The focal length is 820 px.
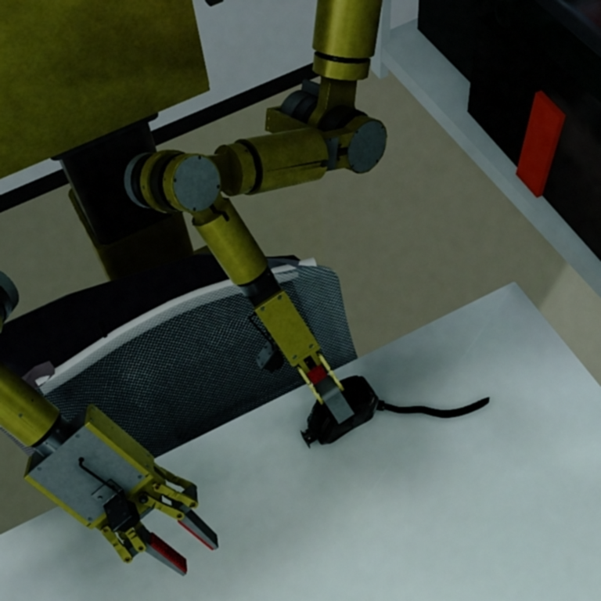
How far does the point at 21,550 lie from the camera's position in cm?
104.4

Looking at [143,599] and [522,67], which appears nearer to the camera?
[143,599]

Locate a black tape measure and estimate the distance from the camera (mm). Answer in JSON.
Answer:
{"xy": [365, 402], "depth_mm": 1048}

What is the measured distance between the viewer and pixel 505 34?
1960mm

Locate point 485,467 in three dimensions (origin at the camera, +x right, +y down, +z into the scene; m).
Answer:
(0.241, 0.217, 1.066)

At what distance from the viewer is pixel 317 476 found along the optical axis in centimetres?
107.3

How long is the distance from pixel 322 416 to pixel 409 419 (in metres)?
0.135

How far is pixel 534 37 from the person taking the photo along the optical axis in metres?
1.953

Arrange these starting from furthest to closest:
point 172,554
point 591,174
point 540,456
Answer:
point 591,174 → point 540,456 → point 172,554

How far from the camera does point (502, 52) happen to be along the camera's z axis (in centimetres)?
196.6

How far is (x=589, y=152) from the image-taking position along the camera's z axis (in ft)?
5.968

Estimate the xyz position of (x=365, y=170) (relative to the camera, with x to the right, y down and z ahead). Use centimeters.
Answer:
(8.7, -17.3, 109.4)

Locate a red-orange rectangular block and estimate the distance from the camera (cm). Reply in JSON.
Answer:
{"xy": [543, 145], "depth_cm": 194.7}

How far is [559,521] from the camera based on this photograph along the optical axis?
40.29 inches

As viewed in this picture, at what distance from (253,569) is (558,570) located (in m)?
0.370

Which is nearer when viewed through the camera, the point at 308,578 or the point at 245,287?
the point at 245,287

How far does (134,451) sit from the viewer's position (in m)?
0.856

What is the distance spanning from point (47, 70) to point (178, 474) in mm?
530

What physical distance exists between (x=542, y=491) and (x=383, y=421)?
0.221 m
